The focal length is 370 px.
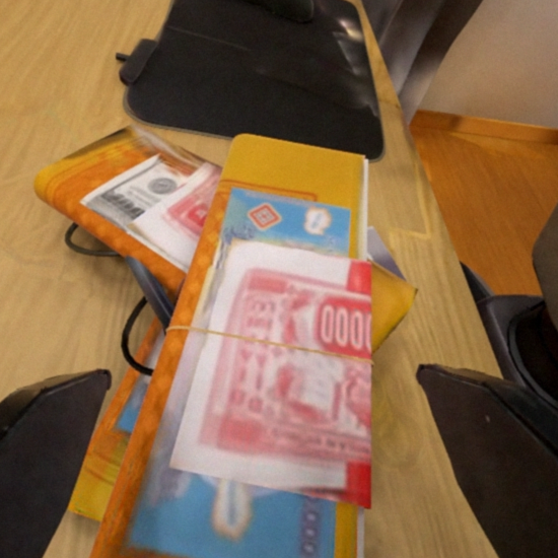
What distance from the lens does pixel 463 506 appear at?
0.220 metres

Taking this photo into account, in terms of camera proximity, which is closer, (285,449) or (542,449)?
(542,449)

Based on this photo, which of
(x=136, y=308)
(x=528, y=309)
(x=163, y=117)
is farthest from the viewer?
(x=528, y=309)

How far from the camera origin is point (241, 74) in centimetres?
38.2

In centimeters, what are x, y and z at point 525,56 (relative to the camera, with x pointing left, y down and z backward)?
(-100.2, -91.7, -151.8)

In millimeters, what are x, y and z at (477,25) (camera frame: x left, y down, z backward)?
(-753, -971, -1398)

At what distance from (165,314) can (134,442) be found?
6.5 centimetres

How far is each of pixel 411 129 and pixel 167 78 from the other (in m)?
1.662

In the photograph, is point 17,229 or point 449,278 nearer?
point 17,229

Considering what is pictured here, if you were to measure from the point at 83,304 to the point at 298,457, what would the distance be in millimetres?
170

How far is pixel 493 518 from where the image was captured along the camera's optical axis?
0.243 feet

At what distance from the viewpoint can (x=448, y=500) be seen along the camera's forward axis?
22.0 cm

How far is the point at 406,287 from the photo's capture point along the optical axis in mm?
195

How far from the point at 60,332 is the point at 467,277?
1.297 ft

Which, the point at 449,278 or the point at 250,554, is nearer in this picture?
the point at 250,554

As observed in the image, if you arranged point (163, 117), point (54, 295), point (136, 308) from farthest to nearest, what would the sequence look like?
point (163, 117)
point (54, 295)
point (136, 308)

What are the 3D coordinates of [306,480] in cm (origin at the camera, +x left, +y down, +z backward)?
(-0.8, 6.4, -12.4)

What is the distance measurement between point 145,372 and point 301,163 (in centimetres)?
13.4

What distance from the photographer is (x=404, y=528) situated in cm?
20.8

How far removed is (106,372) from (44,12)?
47.2cm

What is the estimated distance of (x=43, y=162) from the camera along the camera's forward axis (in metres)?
0.275

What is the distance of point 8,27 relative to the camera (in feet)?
1.147

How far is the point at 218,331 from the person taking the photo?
14.6cm
